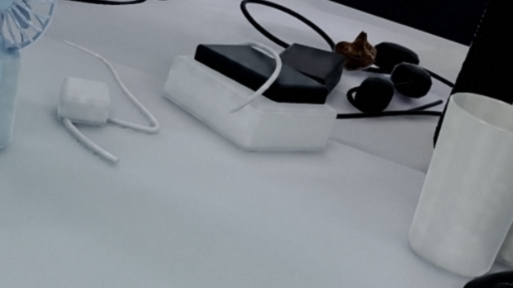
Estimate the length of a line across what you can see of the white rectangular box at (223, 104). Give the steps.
Actual size ≈ 13.3 cm
Opposite edges: (165, 83), (326, 141)
Size in pixels = √((326 − 165)² + (141 − 83)²) = 171 px
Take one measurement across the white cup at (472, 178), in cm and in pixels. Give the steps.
Actual size ≈ 11.9 cm
Opposite edges: (433, 264), (508, 103)
Size in pixels = √((508 − 433)² + (264 − 103)²) = 178 px
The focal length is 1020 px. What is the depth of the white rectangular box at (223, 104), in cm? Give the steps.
Distance = focal length × actual size / size in pixels = 1020 × 13.3 / 171 = 79.3 cm
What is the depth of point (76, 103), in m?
0.687
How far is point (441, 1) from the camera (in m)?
0.994
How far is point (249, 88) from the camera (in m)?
0.766
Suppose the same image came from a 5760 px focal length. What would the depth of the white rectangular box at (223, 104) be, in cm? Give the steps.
Distance = focal length × actual size / size in pixels = 5760 × 13.3 / 171 = 448.0 cm
